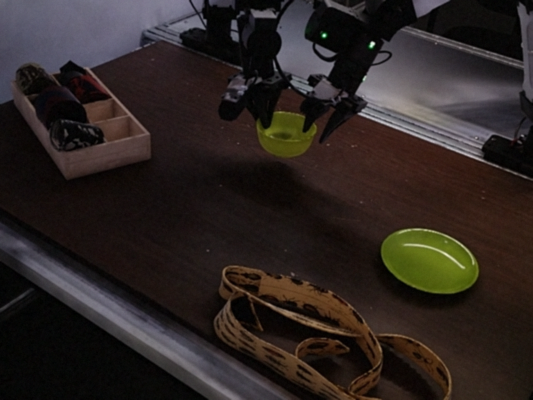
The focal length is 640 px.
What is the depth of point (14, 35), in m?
1.359
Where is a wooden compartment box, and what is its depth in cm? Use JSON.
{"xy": [118, 146], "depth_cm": 113.7}
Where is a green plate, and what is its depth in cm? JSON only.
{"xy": [450, 261], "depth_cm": 102.2}
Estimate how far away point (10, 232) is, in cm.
102.0
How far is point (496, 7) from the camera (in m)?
2.635
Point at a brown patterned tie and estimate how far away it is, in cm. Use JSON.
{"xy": [38, 75], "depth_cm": 123.8}
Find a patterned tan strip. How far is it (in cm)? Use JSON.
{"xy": [257, 282], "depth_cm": 92.2}
